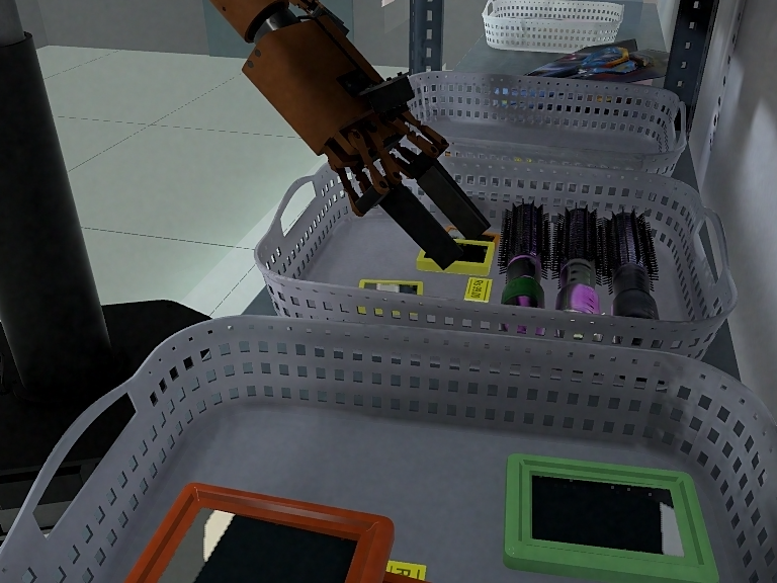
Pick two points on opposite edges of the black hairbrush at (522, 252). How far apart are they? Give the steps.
Actual span ≈ 4.5 cm
Edges: (498, 250), (551, 255)
Span in pixels = √((551 − 498)² + (255 − 250)²) = 53 px
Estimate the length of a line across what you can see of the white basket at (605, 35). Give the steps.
Actual span ≈ 25.7 cm
Edges: (483, 23), (618, 29)
Span in pixels = √((618 − 483)² + (29 − 23)²) = 135 px
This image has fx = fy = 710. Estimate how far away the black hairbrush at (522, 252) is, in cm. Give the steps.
Depth = focal length × actual span / span in pixels = 710 × 4.5 / 53 = 60.3 cm
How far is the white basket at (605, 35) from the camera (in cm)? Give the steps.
Depth = focal length × actual span / span in pixels = 710 × 25.7 / 135 = 135.2 cm
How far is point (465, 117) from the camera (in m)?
0.973
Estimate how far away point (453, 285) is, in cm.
60.9
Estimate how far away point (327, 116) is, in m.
0.482
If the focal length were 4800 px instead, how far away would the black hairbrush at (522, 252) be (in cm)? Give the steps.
Depth = focal length × actual span / span in pixels = 4800 × 4.5 / 53 = 407.5 cm
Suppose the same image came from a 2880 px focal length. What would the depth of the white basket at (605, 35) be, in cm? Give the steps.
Depth = focal length × actual span / span in pixels = 2880 × 25.7 / 135 = 548.3 cm
